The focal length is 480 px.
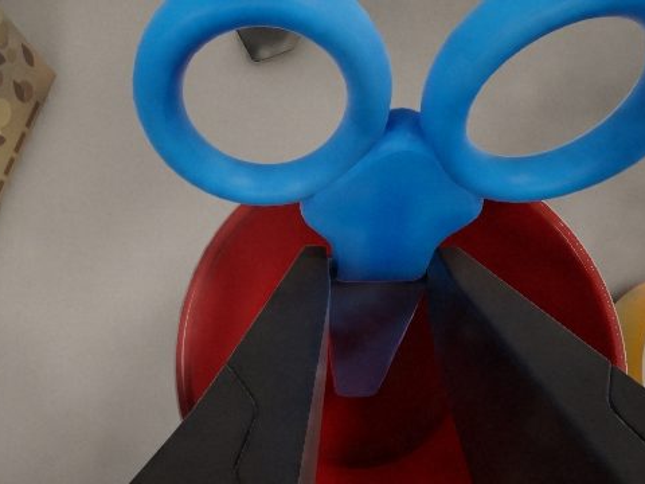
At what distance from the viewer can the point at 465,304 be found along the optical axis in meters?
0.070

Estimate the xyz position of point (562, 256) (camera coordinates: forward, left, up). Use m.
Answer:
(0.096, -0.047, -0.003)

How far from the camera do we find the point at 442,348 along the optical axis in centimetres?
8.0

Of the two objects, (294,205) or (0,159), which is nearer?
(294,205)

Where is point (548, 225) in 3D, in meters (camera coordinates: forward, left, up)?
(0.095, -0.044, 0.003)

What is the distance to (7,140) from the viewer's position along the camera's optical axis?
183 mm

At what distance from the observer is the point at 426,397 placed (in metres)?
0.171

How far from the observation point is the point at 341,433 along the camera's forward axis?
167 millimetres

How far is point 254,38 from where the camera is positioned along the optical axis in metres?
0.208

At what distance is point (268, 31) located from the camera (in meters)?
0.209

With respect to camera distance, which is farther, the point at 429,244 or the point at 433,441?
the point at 433,441

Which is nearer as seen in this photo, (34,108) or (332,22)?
(332,22)

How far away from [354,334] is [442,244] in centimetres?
4.6

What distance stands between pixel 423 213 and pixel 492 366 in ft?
0.074

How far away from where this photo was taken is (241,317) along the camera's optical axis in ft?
0.458

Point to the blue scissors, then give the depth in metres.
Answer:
(403, 198), 0.066 metres

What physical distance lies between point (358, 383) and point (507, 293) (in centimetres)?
7.5
